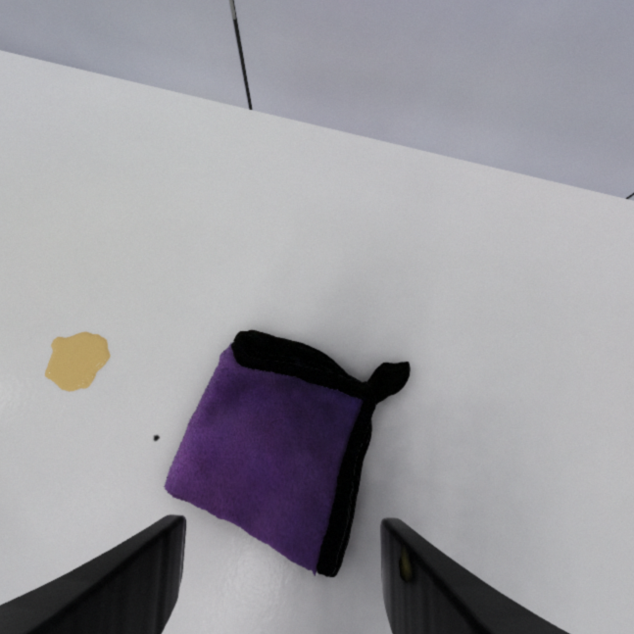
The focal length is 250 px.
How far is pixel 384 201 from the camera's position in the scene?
24.7 centimetres

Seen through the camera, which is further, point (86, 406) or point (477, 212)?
point (477, 212)

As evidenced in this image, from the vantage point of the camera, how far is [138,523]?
13.7 centimetres

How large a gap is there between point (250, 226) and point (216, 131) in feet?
0.436

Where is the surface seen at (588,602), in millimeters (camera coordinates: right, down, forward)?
(151, 160, 136)

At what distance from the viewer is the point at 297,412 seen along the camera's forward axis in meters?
0.153

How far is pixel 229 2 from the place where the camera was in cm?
24.0

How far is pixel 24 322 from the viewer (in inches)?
7.23

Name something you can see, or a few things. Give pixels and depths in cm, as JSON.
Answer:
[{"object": "purple rag", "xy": [289, 415], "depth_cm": 15.1}]

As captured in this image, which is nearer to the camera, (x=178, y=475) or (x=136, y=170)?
(x=178, y=475)

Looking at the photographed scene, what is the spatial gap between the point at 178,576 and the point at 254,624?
0.356 feet

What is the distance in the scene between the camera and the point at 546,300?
8.36 inches

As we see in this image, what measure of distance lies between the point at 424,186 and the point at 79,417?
34.2 cm

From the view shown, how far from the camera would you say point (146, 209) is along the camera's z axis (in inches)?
9.16

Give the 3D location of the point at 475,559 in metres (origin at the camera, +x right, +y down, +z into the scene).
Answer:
(0.092, 0.142, 0.141)

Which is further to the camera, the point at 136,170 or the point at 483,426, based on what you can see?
the point at 136,170

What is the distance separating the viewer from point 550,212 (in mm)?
250

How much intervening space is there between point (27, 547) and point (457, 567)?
23.2 cm
